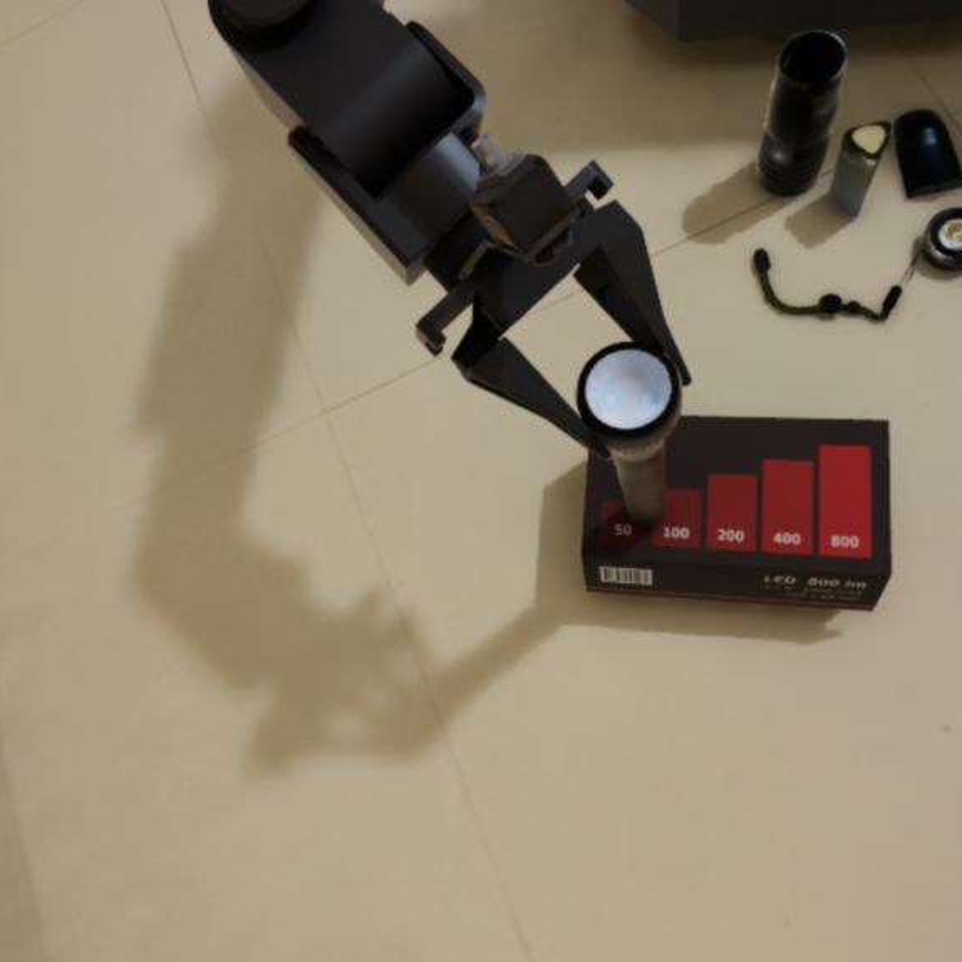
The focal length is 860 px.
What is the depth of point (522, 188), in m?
0.283
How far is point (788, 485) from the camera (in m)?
0.604
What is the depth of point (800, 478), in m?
0.603
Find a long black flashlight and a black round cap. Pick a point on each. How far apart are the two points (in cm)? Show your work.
Long black flashlight: pixel (625, 374), depth: about 39.4 cm
Black round cap: pixel (952, 248), depth: about 69.2 cm
Offset across the image: about 34.5 cm
Depth offset = 69.2 - 39.4 = 29.8 cm
Distance = sqrt(offset across the image^2 + depth offset^2) = sqrt(34.5^2 + 29.8^2) = 45.6 cm
